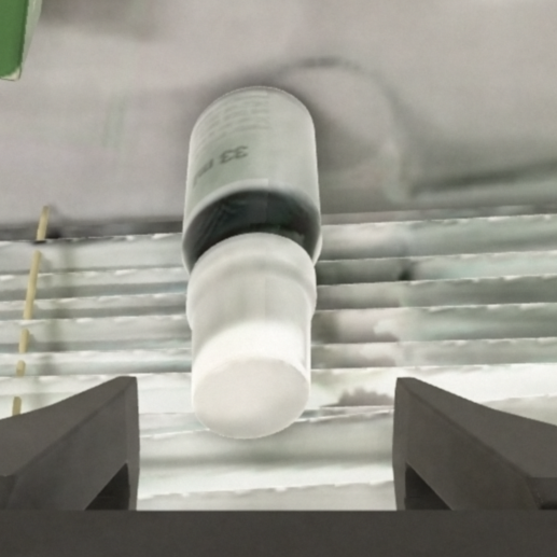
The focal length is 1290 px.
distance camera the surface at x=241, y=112 approx. 24.3 cm
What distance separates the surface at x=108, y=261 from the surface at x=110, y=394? approx. 10.0 cm
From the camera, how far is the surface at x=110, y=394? approx. 15.9 cm
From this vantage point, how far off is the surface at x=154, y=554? approx. 10.0 cm
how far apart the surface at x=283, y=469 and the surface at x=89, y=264 approx. 6.7 cm
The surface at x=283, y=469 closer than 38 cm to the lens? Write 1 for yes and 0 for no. 1
